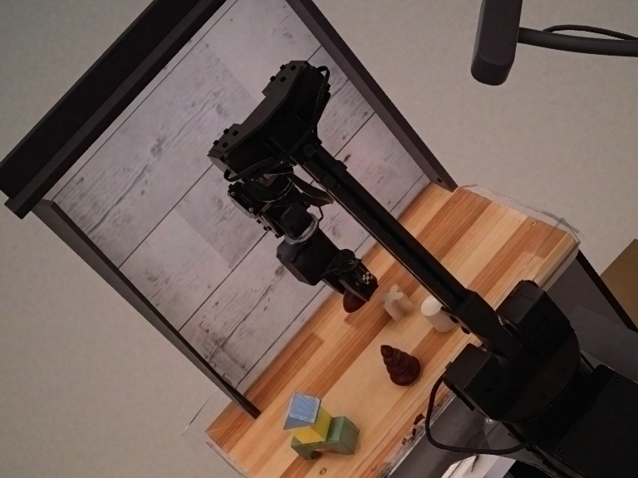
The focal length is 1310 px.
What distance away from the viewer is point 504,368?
109.4cm

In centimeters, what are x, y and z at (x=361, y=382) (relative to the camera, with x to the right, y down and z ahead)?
(4.5, 14.9, 136.4)

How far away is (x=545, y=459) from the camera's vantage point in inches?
43.49

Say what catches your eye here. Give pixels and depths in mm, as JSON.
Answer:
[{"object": "pale cross-shaped block", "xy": [396, 296], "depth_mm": 1378}, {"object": "blue-grey block", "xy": [300, 417], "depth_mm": 1276}, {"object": "green arch block", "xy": [336, 442], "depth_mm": 1291}, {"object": "brown toy tree", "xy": [409, 370], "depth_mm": 1312}]

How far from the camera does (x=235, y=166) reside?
98.1 centimetres

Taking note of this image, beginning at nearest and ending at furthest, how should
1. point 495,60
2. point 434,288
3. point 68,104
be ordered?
1. point 495,60
2. point 434,288
3. point 68,104

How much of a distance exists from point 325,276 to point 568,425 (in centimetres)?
34.0

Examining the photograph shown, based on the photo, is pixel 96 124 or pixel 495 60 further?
pixel 96 124

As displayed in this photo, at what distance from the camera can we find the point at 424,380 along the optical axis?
1313 mm

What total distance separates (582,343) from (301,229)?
29.9 cm

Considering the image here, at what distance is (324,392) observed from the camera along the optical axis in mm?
1387

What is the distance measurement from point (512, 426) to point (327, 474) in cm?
27.3

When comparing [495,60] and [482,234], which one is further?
[482,234]

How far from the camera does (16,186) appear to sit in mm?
1245

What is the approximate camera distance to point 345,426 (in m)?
1.299

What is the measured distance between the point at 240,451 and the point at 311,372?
11.4cm

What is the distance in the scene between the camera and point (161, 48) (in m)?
1.270

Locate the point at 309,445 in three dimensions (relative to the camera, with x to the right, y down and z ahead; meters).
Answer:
(-0.010, 0.207, 1.309)
